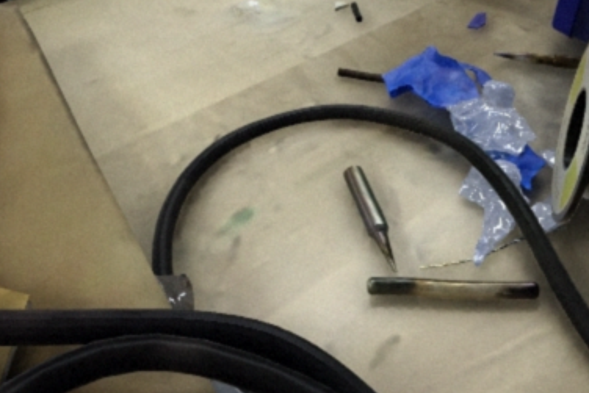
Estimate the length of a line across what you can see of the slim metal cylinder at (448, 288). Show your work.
Real size: about 4.7 cm
Edges: (366, 285), (540, 292)
Size in pixels = sqrt((540 - 366)^2 + (292 - 285)^2) = 174 px
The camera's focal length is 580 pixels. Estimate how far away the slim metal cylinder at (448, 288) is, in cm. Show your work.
Distance from the camera = focal length * real size / size in pixels = 580 * 4.7 / 174 = 15.7 cm
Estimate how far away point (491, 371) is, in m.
0.147
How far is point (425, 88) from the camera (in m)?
0.215
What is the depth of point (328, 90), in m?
0.229
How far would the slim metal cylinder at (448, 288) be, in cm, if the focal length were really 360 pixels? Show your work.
Distance from the camera = focal length * real size / size in pixels = 360 * 4.7 / 174 = 9.7 cm
